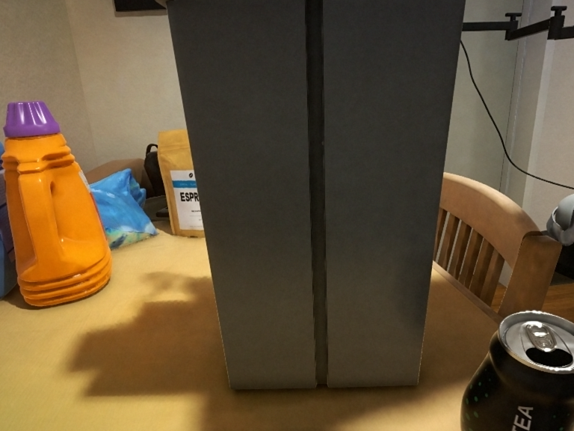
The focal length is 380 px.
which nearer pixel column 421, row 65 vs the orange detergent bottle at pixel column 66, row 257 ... pixel column 421, row 65
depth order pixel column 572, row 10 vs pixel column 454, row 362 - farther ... pixel column 572, row 10
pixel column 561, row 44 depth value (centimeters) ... 168
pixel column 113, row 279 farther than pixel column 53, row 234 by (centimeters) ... 11
